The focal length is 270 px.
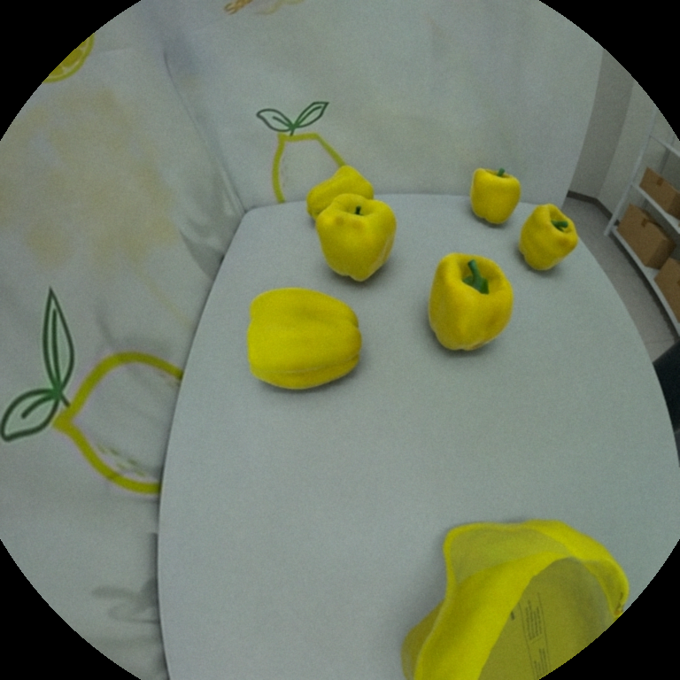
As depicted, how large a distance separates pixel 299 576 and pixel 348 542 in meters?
0.05

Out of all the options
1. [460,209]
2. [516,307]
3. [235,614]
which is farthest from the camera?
[460,209]

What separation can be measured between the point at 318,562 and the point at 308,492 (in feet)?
0.19

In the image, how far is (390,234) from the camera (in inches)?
9.54

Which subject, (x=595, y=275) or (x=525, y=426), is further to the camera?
(x=595, y=275)

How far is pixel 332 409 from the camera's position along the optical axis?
0.22 m

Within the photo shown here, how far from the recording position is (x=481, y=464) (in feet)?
0.58

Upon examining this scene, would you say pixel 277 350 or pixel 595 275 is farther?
pixel 595 275

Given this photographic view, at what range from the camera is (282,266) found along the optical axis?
319mm

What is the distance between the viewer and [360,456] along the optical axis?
0.640ft

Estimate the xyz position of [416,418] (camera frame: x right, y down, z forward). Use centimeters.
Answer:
(6.2, 6.3, 20.6)

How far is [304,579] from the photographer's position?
0.474 feet

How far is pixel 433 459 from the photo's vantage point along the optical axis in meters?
0.19

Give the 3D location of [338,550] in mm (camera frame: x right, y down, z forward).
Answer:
(-1, 153, 157)

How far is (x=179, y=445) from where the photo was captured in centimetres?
20.9

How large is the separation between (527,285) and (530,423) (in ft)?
0.56

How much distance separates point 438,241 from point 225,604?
44.8 centimetres
